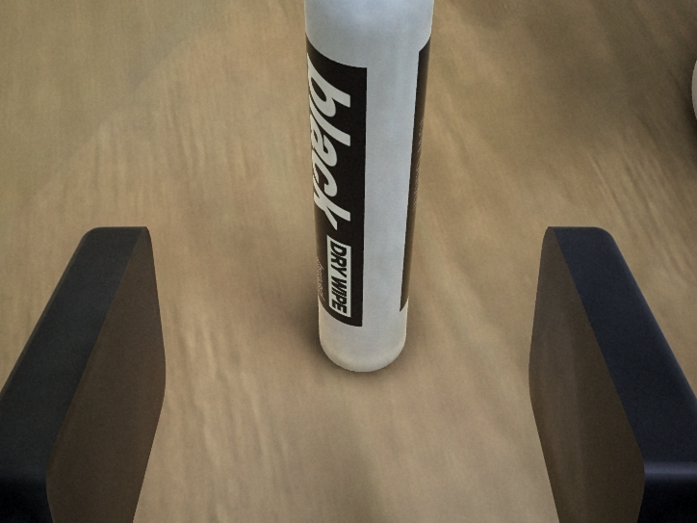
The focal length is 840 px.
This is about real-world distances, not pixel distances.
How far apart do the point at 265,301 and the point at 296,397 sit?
0.024 m

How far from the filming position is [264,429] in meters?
0.166

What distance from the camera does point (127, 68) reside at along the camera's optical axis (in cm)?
22.6

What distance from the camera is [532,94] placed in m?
0.219

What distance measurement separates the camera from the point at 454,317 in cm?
18.1

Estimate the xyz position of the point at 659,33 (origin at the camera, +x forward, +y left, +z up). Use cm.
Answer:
(23.3, -8.6, 6.3)

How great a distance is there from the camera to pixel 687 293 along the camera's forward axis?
184mm

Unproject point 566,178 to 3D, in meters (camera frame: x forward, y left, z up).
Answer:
(0.203, -0.053, 0.020)

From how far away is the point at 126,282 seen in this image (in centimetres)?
7.7

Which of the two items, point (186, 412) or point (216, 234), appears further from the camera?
point (216, 234)

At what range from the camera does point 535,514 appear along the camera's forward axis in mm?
156

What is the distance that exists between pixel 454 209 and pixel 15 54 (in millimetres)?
127

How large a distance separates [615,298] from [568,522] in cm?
2.1

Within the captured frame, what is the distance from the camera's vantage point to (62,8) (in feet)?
0.788

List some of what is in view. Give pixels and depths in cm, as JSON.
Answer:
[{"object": "white marker", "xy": [375, 200], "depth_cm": 12.8}]

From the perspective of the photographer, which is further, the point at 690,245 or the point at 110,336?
the point at 690,245

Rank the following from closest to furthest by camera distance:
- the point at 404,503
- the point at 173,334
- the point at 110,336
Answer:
1. the point at 110,336
2. the point at 404,503
3. the point at 173,334

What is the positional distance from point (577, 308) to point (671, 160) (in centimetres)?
14.8
